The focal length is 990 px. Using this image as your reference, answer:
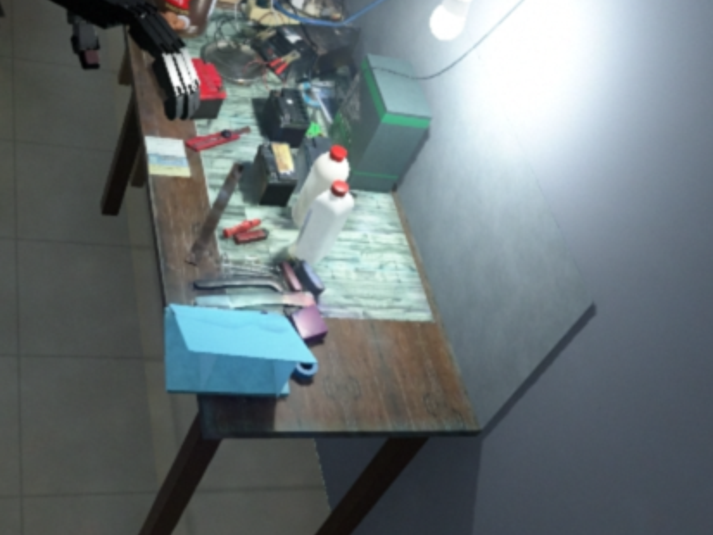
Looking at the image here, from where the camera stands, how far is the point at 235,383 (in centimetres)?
182.7

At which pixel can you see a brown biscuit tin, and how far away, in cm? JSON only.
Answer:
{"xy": [189, 7], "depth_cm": 237.0}

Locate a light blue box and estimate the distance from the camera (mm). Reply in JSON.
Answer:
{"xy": [190, 347], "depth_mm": 1681}

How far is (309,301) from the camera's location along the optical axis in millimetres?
2029

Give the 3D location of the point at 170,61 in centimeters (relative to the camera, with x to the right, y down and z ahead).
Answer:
(-25.8, -28.4, 135.3)

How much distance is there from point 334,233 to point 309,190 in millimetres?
112

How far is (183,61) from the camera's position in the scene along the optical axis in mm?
1398

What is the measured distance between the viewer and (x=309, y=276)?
2041mm

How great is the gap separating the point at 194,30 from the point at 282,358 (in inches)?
41.62

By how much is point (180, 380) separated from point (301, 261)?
403 mm

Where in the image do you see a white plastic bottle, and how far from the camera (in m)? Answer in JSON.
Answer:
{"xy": [321, 228], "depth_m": 2.025}

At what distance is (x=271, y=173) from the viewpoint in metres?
2.112

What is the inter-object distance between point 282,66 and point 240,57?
0.148 meters

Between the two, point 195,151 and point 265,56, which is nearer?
point 195,151

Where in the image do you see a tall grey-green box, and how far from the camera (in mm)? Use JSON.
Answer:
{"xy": [372, 161], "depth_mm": 2250}

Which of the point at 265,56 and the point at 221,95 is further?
the point at 265,56

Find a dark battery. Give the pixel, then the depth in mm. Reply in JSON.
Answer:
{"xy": [287, 128], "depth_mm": 2269}

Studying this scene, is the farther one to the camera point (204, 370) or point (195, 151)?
point (195, 151)

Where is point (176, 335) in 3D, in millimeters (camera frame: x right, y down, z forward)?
(-337, 127, 1847)

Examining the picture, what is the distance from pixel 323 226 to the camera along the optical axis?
2.021m

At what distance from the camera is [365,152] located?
222.2 cm

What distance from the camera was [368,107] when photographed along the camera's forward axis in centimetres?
221.9
